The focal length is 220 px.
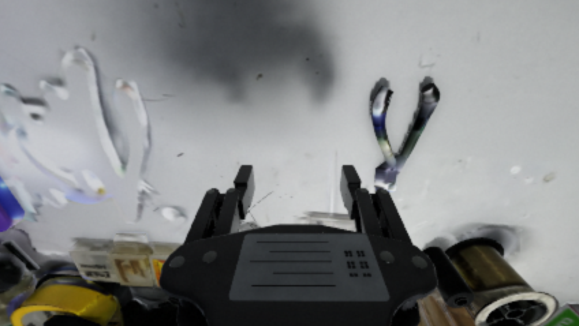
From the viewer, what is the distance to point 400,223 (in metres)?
0.094

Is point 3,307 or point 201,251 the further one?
point 3,307

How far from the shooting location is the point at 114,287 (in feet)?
0.974

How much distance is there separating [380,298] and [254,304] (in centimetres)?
3.5

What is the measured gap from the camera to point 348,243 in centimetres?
7.9

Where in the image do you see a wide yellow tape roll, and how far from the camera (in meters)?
(29, 323), 0.276 meters

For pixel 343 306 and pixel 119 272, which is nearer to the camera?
pixel 343 306

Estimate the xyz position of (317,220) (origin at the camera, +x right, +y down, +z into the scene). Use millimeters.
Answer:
(32, 64, 239)

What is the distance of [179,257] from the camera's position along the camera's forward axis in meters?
0.076

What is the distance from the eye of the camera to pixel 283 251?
7.7cm

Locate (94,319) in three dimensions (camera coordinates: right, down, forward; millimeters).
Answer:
(-221, 182, 268)

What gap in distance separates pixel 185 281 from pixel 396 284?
6.4cm

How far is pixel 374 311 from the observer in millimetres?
60

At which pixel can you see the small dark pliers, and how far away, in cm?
(428, 104), 17.1 cm

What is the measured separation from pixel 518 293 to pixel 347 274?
25.2 cm

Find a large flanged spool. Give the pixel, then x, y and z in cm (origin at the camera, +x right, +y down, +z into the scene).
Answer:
[499,288], at (21.2, 12.8, 21.7)

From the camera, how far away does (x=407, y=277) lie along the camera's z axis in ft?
0.223

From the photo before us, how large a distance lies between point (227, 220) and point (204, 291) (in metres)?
0.034

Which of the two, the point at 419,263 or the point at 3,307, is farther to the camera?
the point at 3,307

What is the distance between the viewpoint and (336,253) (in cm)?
7.6
